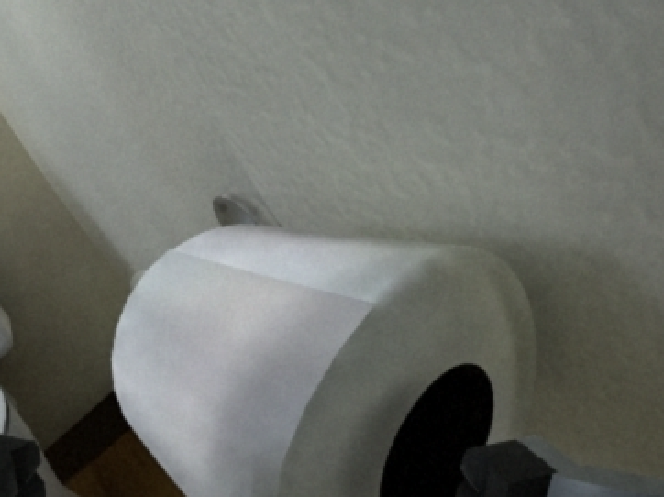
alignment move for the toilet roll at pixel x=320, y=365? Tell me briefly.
Go 0.013 m to the right and 0.022 m up.
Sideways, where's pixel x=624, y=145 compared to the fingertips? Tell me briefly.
Best guess: 0.087 m to the right.
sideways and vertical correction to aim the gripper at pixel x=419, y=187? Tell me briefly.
Shift it 0.057 m to the right and 0.058 m up.
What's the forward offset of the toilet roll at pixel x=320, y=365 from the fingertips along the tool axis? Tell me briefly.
The toilet roll at pixel x=320, y=365 is 0.007 m ahead.
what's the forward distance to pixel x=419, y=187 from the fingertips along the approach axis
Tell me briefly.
I'd say 0.078 m.
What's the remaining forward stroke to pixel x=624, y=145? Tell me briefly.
About 0.010 m along the axis.
